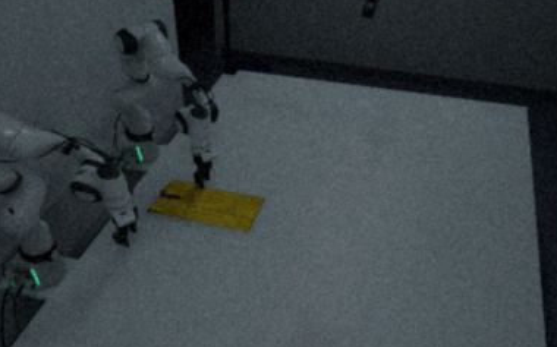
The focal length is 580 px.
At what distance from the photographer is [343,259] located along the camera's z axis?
81.94 inches

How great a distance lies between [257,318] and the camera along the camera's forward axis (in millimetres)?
1867

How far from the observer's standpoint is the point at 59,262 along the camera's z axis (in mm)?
2118

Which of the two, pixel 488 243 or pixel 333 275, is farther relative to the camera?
pixel 488 243

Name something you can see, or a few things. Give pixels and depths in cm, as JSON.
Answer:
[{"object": "shirt", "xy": [223, 208], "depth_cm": 228.7}]

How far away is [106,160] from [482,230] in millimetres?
1400

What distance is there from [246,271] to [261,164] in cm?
63.2

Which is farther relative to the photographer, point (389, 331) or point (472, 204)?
point (472, 204)

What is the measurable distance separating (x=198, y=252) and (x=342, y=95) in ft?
4.263

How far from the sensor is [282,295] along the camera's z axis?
1.947 meters

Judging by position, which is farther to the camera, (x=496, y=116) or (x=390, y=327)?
(x=496, y=116)

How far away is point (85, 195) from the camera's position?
5.874 ft

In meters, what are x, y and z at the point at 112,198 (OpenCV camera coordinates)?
(-0.525, 0.079, 1.797)

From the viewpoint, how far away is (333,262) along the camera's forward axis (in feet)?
6.788

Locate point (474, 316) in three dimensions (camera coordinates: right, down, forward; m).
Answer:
(0.628, 0.463, 1.889)

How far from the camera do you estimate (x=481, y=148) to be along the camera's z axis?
264.2 cm

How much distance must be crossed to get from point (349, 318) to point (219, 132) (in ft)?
3.924

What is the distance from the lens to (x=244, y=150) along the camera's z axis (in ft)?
8.584
